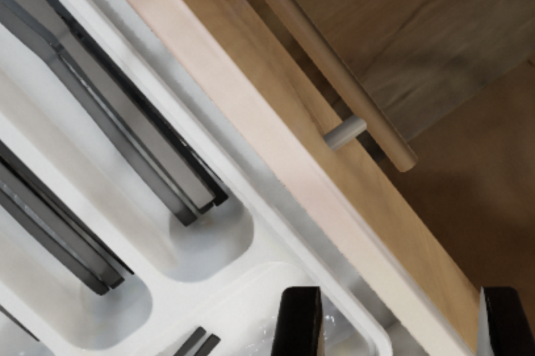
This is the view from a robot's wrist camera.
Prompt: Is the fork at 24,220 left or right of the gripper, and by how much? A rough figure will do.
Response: 19 centimeters left.

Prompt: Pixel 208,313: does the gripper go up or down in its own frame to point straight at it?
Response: Down.

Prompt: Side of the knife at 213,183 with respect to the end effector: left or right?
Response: Left.

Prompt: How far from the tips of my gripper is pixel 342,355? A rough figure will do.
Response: 27 centimeters.

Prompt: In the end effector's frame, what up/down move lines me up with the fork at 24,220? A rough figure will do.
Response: 8 centimeters down.

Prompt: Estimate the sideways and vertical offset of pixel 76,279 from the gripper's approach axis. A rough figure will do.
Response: 17 centimeters left / 12 centimeters down.

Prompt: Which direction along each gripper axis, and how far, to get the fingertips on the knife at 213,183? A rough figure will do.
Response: 9 centimeters left / 7 centimeters down / 23 centimeters forward.

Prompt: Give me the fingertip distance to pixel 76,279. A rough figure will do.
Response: 30 centimeters.

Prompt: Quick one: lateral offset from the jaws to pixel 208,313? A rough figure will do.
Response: 10 centimeters left.

